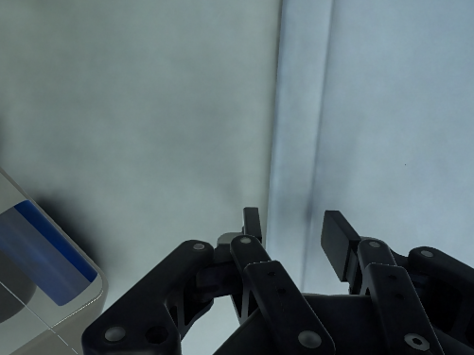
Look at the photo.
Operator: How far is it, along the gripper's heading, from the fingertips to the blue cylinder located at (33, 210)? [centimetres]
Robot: 1.3 centimetres
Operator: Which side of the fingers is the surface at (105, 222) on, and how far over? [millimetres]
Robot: 114 millimetres to the left
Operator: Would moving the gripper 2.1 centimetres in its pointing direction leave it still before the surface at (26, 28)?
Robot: Yes
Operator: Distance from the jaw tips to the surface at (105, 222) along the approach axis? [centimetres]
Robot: 2.8 centimetres
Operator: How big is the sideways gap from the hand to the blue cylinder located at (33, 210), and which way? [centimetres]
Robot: 14.8 centimetres to the left
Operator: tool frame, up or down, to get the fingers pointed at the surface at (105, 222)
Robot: Down
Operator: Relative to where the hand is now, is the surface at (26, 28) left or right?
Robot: Left
